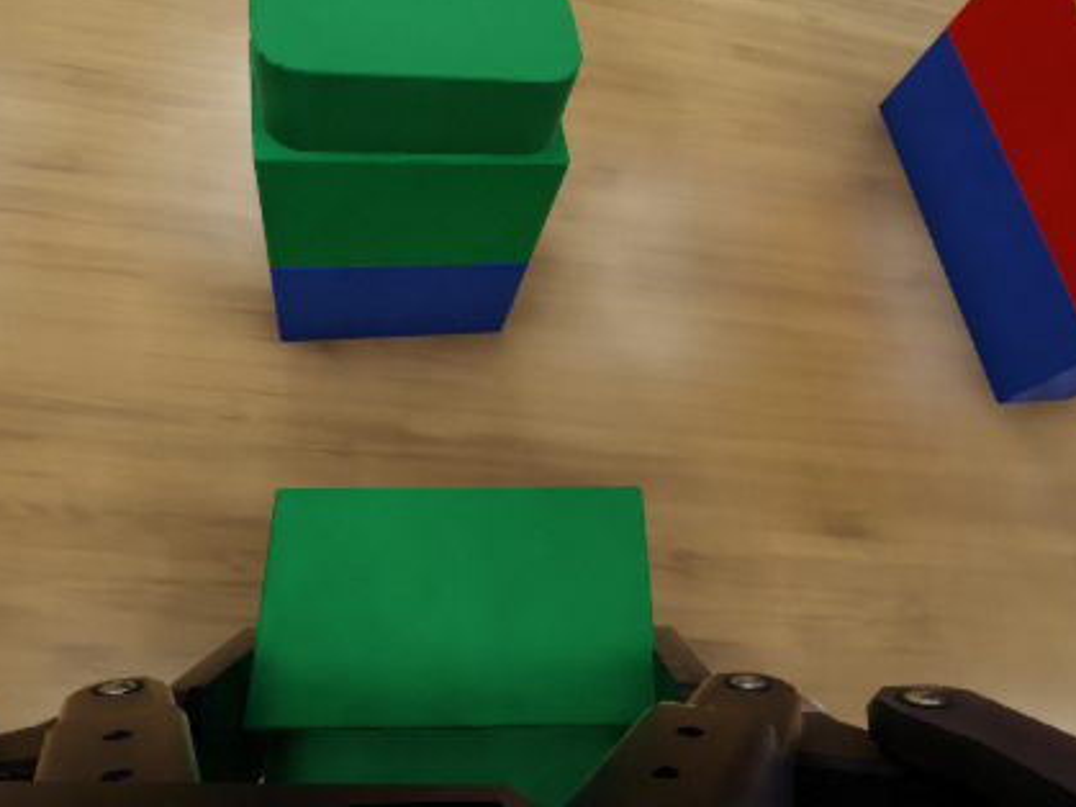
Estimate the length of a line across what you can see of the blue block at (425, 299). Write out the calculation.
True size ≈ 6.2 cm
Opposite edges: (274, 305), (515, 297)
Size in pixels = √((515 − 274)² + (305 − 297)²) = 241 px
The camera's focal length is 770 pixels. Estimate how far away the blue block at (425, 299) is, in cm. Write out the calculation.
Distance = focal length × true size / size in pixels = 770 × 6.2 / 241 = 19.8 cm
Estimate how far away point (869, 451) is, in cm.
23.9
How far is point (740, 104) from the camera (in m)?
0.29
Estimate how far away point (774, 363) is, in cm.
24.5
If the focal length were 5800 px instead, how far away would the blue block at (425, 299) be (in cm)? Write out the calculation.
Distance = focal length × true size / size in pixels = 5800 × 6.2 / 241 = 149.2 cm
